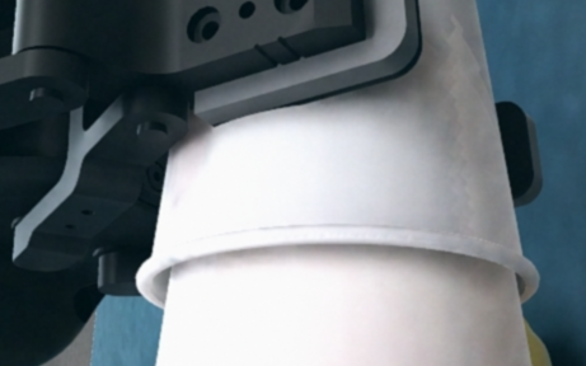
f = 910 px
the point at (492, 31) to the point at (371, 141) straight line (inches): 8.9
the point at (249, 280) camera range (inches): 5.6
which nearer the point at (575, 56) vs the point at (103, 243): point at (103, 243)
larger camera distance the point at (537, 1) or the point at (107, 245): point at (537, 1)
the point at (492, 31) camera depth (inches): 13.9
